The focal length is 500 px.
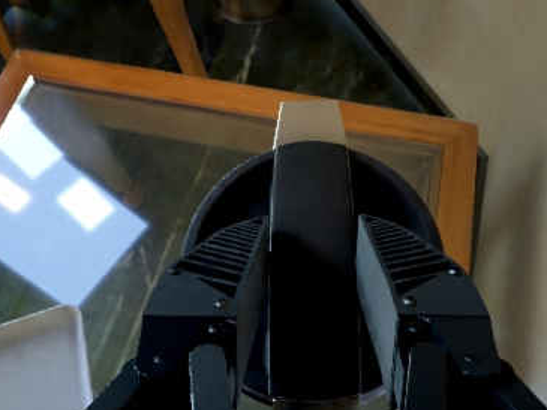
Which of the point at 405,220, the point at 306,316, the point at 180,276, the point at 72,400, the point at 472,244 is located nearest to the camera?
the point at 180,276

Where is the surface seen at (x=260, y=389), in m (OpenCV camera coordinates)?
(-0.004, 0.061, 0.169)

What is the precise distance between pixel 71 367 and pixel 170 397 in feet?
1.48

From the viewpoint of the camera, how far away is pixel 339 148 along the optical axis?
0.20 metres

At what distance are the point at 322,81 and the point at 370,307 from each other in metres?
0.95

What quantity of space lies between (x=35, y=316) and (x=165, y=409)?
1.498 feet

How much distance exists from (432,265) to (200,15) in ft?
3.72

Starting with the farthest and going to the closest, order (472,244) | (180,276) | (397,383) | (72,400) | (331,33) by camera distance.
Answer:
1. (331,33)
2. (472,244)
3. (72,400)
4. (180,276)
5. (397,383)

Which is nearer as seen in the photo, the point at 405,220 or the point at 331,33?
the point at 405,220

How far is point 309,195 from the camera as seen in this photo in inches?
7.22

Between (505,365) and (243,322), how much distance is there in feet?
0.21

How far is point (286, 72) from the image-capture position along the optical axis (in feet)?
3.51

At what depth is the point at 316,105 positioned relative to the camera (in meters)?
0.22

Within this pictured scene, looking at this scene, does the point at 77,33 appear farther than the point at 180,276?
Yes

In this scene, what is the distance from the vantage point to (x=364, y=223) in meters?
0.17

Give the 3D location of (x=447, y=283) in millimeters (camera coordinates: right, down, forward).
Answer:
(46, 21, 129)

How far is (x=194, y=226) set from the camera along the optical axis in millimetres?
193

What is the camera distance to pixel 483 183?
880mm

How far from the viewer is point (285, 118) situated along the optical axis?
22.1cm

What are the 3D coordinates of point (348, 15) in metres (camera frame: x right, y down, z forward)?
(0.175, -0.442, 1.114)

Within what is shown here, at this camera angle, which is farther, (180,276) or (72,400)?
(72,400)

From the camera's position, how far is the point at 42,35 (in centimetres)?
116.3
